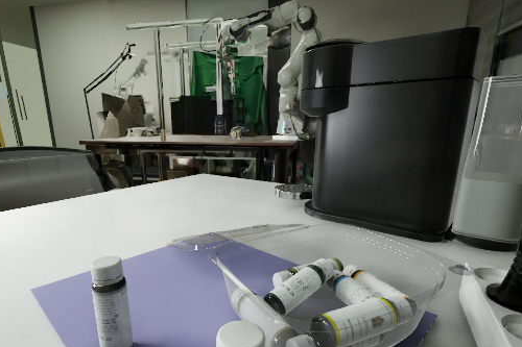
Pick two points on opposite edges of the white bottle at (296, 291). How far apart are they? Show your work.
Physical size ≈ 2.3 cm
Edges: (288, 279), (303, 300)
Apparent size = √((303 - 288)² + (300 - 279)²) = 26 px
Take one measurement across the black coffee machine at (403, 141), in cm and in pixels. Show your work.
Physical size ≈ 30.0 cm
Edges: (394, 38), (412, 238)
Apparent size = √((412 - 394)² + (238 - 38)²) = 201 px
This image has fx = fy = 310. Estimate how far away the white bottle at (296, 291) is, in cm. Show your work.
Depth = focal length × physical size / apparent size = 310 × 2.3 / 26 = 27.4 cm
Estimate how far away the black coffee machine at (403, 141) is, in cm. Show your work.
Depth = focal length × physical size / apparent size = 310 × 30.0 / 201 = 46.3 cm
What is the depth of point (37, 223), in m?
0.57
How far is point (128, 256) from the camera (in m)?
0.42
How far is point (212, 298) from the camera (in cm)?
31.9
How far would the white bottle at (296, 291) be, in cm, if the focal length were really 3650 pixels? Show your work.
Depth = focal length × physical size / apparent size = 3650 × 2.3 / 26 = 322.9 cm
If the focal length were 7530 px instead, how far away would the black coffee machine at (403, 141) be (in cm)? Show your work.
Depth = focal length × physical size / apparent size = 7530 × 30.0 / 201 = 1123.9 cm
